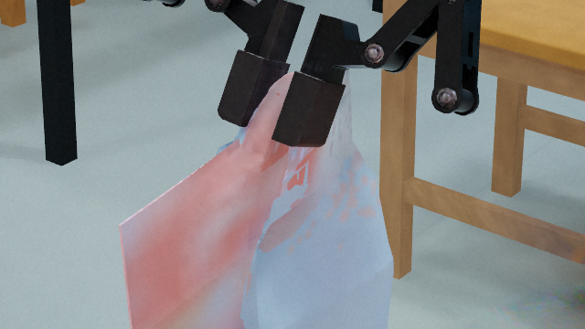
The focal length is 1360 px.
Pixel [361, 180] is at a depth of 407 millimeters.
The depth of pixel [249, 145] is 343 millimeters.
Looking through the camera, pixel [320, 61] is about 337 millimeters away.
